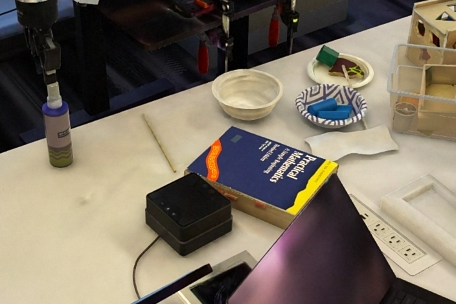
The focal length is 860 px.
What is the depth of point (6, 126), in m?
3.15
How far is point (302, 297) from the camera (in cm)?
130.5
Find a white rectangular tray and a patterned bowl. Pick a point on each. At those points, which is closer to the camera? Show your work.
White rectangular tray: pixel (443, 210), depth ≈ 158.7 cm
Patterned bowl: pixel (342, 94), depth ≈ 188.2 cm
Compare the depths: 158.7 < 188.2
Closer: white rectangular tray
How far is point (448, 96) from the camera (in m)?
1.82
